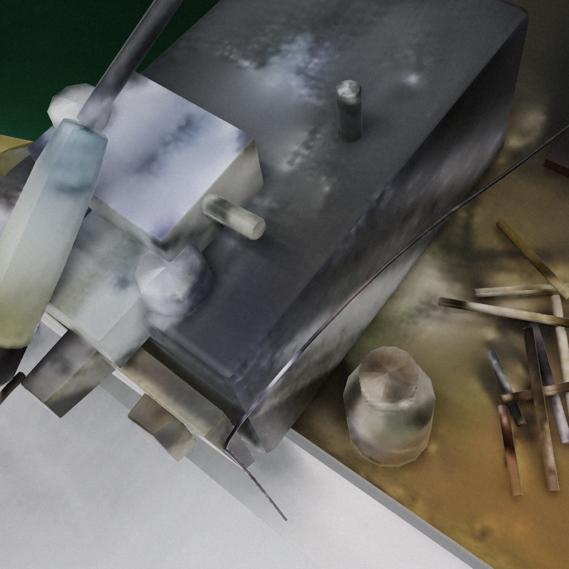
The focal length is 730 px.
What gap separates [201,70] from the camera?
247 millimetres

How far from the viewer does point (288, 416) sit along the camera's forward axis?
24.3 cm

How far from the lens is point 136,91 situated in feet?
0.71

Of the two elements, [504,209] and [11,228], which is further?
[504,209]

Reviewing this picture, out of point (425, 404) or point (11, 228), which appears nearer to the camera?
point (11, 228)

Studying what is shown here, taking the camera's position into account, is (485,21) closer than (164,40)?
Yes

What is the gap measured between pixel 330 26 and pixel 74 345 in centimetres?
13.7

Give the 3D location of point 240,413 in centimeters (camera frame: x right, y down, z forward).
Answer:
(-1.3, 3.8, 21.4)

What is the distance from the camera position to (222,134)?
0.20m

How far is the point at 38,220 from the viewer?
18.2 centimetres

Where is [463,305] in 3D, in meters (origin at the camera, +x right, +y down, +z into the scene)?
(0.064, 0.007, 0.261)

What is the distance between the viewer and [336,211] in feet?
0.69

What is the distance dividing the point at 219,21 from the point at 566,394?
0.18 m

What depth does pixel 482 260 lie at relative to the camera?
0.28 metres

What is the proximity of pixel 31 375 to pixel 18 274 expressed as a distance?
0.124 feet

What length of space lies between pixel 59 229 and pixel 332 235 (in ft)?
0.24

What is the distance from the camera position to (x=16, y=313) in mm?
191
